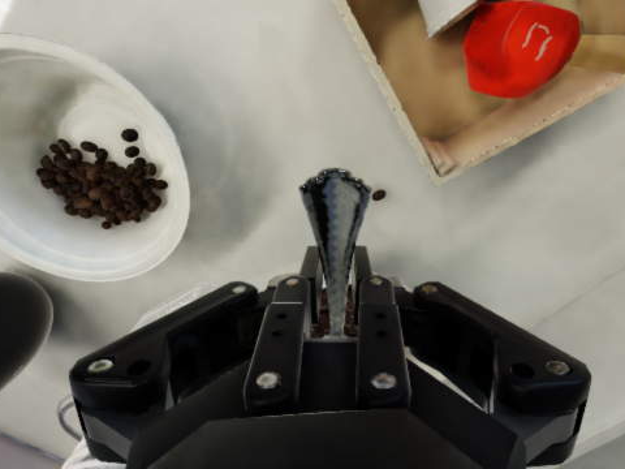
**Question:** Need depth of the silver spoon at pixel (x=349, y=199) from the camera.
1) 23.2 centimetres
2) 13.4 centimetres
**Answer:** 2) 13.4 centimetres

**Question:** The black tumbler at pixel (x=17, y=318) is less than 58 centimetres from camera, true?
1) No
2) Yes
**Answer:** 2) Yes

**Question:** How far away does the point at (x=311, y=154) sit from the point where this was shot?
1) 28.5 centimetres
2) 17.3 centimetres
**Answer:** 1) 28.5 centimetres

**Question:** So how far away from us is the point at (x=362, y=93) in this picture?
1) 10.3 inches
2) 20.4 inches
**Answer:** 1) 10.3 inches

